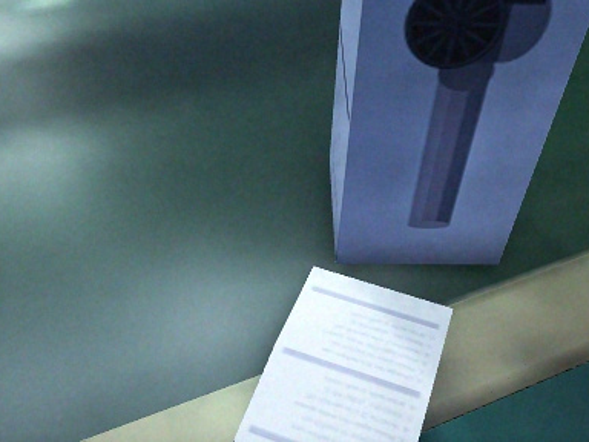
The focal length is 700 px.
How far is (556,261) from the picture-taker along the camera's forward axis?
0.946 ft

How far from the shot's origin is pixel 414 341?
0.255 metres

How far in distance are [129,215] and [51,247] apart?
0.114ft

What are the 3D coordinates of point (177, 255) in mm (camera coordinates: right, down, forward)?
(-48, 14, 287)

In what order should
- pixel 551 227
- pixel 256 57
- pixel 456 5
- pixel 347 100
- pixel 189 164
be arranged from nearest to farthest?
pixel 456 5 → pixel 347 100 → pixel 551 227 → pixel 189 164 → pixel 256 57

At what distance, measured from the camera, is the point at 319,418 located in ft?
0.767

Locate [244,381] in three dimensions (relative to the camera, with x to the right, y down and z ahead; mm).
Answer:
(-18, 57, 247)

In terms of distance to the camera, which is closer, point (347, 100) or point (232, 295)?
point (347, 100)

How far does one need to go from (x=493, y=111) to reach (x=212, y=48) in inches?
8.02

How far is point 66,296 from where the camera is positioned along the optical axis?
0.272 meters

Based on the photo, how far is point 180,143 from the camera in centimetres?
33.3

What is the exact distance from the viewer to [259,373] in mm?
251

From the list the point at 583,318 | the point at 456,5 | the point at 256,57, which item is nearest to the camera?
the point at 456,5

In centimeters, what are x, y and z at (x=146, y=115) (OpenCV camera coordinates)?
(-7.4, -5.2, 34.6)

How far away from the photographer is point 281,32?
398 mm

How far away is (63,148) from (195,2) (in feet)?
0.461

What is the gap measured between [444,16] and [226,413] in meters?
0.146

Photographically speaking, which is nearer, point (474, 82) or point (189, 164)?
point (474, 82)

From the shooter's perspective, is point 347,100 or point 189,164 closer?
point 347,100

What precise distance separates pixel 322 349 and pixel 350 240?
0.152 feet

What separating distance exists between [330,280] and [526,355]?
78 millimetres

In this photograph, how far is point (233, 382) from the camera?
0.248 m

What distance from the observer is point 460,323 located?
0.868 ft
